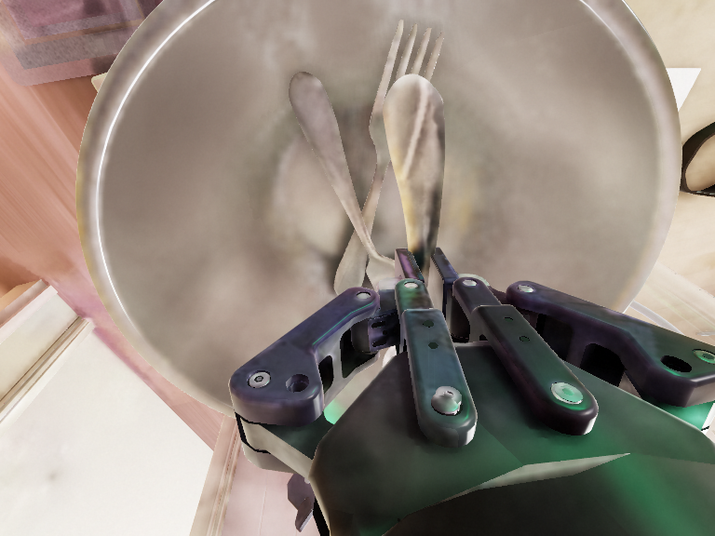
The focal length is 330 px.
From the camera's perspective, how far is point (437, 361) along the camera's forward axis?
81 millimetres

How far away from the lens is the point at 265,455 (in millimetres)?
86

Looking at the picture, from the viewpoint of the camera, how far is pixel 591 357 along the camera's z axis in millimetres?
112

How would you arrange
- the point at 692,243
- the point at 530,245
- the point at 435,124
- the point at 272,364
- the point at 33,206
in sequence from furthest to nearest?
the point at 33,206
the point at 692,243
the point at 530,245
the point at 435,124
the point at 272,364

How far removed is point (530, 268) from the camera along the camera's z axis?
0.230 m

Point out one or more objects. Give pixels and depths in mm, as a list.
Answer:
- metal utensil (413,113): 133 mm

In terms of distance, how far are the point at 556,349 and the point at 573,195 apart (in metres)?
0.112

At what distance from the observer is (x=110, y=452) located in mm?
1441

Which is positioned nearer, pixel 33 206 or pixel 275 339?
pixel 275 339

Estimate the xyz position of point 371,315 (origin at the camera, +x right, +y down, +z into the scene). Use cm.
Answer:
(0.5, 1.7, 11.6)

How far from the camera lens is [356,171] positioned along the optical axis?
259mm

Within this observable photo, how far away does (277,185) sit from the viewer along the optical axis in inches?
10.21

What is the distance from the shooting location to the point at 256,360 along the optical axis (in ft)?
0.291

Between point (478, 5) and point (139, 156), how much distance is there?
0.149 metres

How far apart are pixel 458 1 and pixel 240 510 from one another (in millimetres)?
830

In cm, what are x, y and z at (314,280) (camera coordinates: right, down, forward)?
(-3.8, 1.1, 29.3)

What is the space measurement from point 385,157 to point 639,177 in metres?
0.127

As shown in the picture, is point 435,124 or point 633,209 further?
point 633,209
